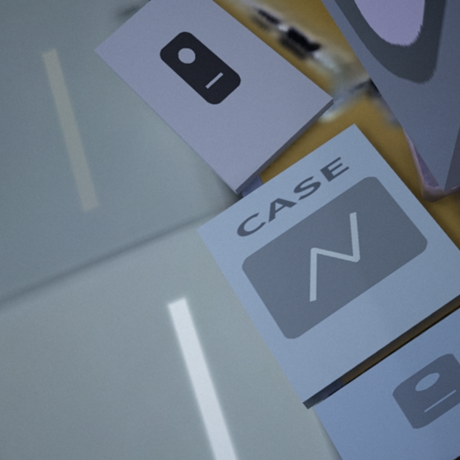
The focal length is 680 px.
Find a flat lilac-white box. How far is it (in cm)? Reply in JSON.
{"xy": [174, 67], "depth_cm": 54.2}
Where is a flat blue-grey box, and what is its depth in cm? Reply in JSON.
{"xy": [439, 419], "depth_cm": 37.6}
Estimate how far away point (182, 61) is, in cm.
54.3
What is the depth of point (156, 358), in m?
0.519
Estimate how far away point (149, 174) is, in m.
0.586
